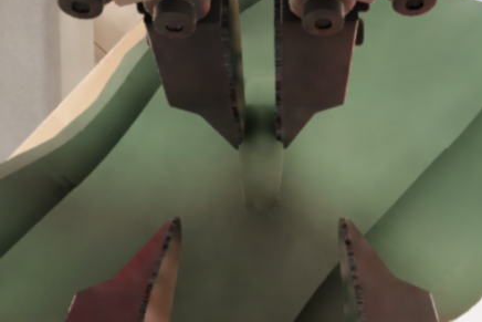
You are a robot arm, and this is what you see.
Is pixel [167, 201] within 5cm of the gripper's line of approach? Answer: yes
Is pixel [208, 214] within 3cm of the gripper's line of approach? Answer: yes
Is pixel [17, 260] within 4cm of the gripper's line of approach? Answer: no
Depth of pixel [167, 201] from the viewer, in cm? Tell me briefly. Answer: 17.5cm from the camera.
